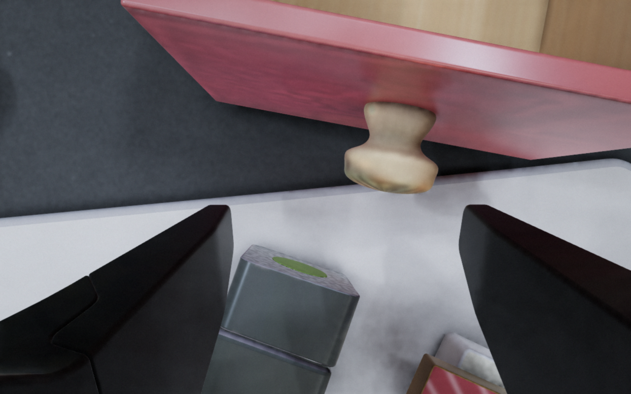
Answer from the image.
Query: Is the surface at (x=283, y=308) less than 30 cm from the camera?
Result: yes
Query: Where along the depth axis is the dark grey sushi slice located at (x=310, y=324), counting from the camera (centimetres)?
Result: Somewhere near 14 cm.
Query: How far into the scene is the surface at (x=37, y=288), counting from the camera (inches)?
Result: I'd estimate 7 in.
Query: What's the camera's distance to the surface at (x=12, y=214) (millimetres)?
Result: Roughly 178 mm.
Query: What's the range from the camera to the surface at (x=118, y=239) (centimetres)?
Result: The depth is 17 cm.
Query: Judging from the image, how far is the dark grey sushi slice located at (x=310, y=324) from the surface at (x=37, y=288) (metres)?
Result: About 0.10 m apart.
